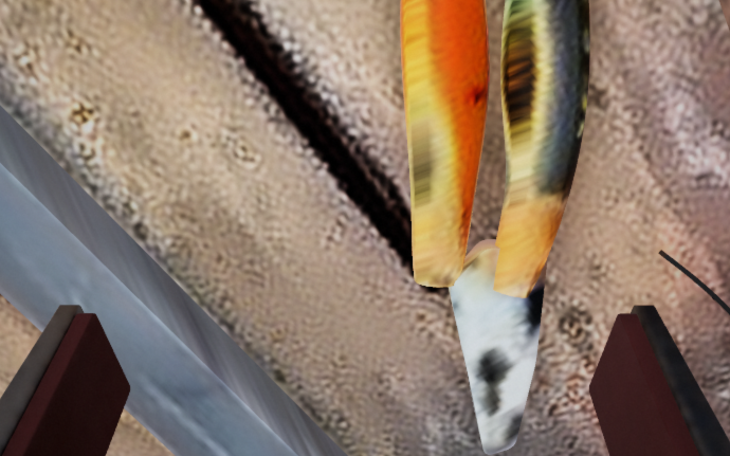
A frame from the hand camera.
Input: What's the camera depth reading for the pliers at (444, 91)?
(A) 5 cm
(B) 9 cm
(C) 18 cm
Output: C
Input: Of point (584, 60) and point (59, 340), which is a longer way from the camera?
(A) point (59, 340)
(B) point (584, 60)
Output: B
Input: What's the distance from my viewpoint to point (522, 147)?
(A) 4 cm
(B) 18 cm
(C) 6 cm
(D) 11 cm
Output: B
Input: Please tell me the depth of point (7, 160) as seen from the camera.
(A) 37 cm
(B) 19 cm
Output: B
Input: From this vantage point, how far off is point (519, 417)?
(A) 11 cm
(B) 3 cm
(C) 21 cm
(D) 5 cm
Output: C
